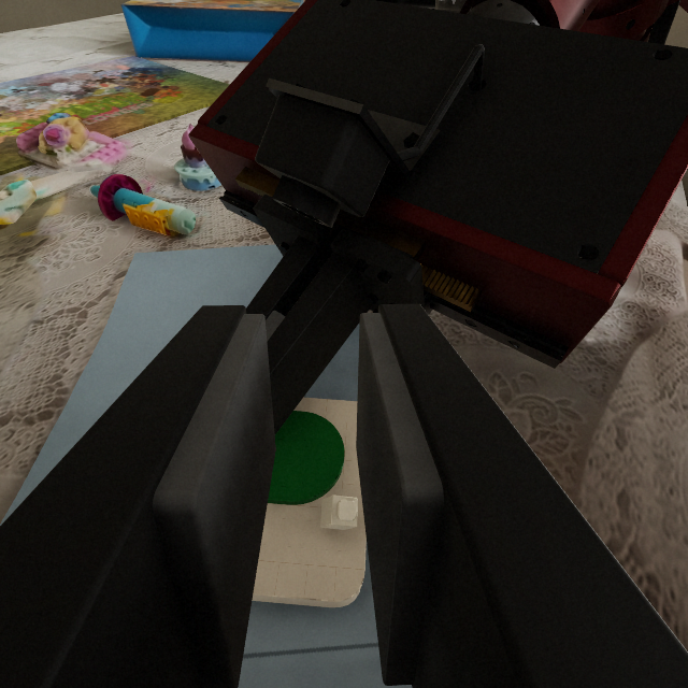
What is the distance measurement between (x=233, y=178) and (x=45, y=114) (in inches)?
13.86

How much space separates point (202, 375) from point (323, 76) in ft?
0.457

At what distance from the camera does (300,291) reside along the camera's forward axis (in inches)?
4.91

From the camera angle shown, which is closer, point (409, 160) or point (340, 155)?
point (340, 155)

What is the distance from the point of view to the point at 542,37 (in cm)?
12.2

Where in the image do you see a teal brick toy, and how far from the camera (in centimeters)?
(174, 217), 23.5 centimeters

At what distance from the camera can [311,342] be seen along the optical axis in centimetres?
11.8

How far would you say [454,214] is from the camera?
0.105m

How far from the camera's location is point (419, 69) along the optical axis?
12.9 centimetres

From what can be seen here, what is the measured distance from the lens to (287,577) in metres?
0.108

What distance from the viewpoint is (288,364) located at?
0.114 metres

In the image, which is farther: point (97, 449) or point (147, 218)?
point (147, 218)

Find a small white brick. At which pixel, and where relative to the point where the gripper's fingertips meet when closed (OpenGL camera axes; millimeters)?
(337, 511), offset (3, -39, -42)

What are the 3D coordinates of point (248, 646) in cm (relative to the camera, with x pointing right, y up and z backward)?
(-2.6, -8.4, -10.9)

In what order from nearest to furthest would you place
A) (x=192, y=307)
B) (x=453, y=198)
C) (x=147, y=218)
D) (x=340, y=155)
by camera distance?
(x=340, y=155) → (x=453, y=198) → (x=192, y=307) → (x=147, y=218)

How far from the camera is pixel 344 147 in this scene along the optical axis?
8.6cm

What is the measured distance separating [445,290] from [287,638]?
109 mm

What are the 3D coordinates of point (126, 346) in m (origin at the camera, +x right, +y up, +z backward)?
(-0.100, -0.001, -0.180)

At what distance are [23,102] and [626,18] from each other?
50.2cm
